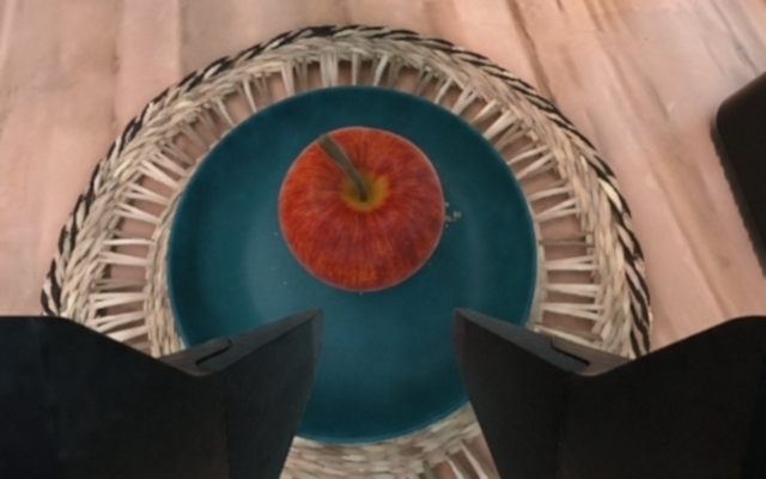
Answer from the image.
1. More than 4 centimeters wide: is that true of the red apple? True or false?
True.
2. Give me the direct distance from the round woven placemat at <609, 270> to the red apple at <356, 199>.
~17.7 centimeters.
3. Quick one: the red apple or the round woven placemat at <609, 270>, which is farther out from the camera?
The round woven placemat.
